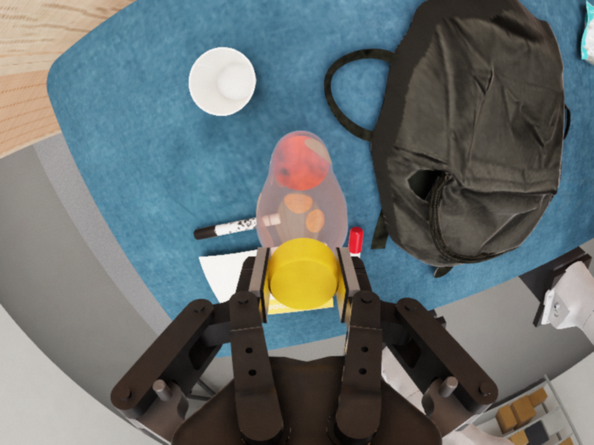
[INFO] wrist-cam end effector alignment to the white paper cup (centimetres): 10.2 left / 10.0 up
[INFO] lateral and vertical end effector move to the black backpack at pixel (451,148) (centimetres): 19.9 right / 1.9 up
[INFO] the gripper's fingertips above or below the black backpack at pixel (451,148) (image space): below
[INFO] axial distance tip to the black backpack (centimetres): 21.5
